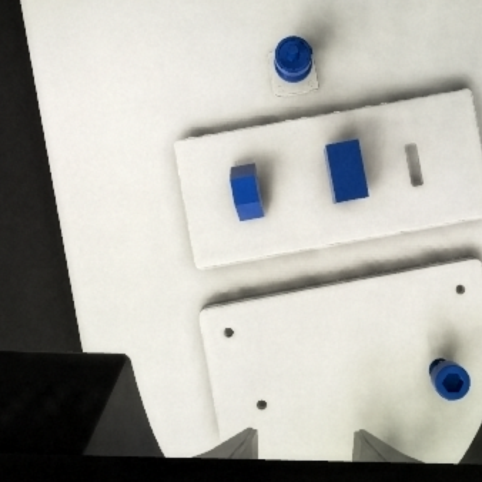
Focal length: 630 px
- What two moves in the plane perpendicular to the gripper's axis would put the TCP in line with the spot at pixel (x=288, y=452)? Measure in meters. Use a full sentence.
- The gripper should go 0.007 m to the left and 0.069 m down.
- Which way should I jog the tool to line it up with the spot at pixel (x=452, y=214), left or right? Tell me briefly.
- right
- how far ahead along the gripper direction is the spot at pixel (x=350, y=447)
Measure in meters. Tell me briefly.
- About 0.054 m, forward only.
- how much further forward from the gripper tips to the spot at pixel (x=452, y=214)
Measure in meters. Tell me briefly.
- It's 0.101 m.
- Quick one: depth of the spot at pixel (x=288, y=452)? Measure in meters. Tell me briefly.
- It's about 0.240 m away.
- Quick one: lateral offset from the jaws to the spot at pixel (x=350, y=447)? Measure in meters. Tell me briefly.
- Estimate: 0.016 m to the right.
